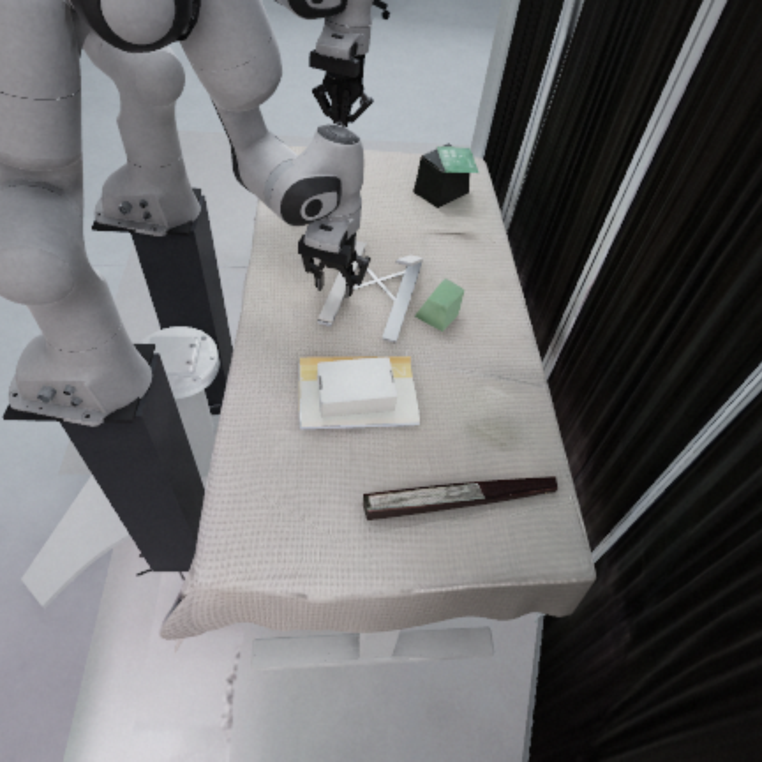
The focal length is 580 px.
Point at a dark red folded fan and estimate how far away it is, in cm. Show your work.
Location: (503, 491)
Opposite edges: (363, 507), (557, 483)
Size in pixels = √((557 − 363)² + (507 − 483)²) = 195 px
True size ≈ 32.4 cm
Depth = focal length × true size ÷ size in pixels = 580 × 32.4 ÷ 195 = 96.4 cm
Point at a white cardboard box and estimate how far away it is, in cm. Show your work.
Location: (351, 395)
Opposite edges: (317, 390), (394, 383)
Size in pixels = √((394 − 317)² + (390 − 383)²) = 77 px
True size ≈ 13.3 cm
Depth = focal length × true size ÷ size in pixels = 580 × 13.3 ÷ 77 = 100.2 cm
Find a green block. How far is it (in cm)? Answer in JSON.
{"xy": [447, 309], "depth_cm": 111.7}
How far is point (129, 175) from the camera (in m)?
1.21
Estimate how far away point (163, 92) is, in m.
1.02
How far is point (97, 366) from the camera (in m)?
0.91
